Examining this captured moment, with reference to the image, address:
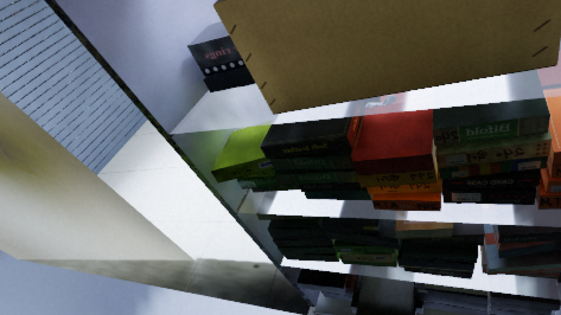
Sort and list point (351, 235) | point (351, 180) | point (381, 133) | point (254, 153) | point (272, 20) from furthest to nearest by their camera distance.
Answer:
point (351, 235) > point (254, 153) > point (351, 180) > point (381, 133) > point (272, 20)

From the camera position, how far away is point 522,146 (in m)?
0.362

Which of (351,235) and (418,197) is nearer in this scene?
(418,197)

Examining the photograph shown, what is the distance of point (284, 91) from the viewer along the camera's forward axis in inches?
16.30

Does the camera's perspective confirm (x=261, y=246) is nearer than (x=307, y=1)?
No

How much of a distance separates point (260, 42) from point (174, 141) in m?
0.243

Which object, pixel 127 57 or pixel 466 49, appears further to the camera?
pixel 127 57

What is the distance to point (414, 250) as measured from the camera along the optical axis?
57.1 cm

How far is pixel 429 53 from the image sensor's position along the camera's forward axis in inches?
12.80

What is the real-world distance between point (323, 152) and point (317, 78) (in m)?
0.130

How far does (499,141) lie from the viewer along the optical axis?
0.376 m

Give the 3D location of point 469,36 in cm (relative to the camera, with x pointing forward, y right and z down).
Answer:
(30.1, 17.8, -11.5)

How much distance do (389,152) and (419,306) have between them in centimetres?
50.6

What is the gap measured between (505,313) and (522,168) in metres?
0.449

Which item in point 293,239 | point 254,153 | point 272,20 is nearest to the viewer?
point 272,20

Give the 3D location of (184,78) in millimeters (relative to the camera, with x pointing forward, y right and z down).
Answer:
(562, -152, -127)

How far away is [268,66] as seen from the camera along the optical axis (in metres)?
0.394

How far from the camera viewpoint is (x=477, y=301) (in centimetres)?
67.3

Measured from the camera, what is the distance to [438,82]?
34.4cm

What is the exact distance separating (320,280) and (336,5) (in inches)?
24.28

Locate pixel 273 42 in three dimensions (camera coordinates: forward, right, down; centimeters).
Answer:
(36.8, -0.7, -12.6)

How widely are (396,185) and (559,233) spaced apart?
0.760 ft

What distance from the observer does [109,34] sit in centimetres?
46.2
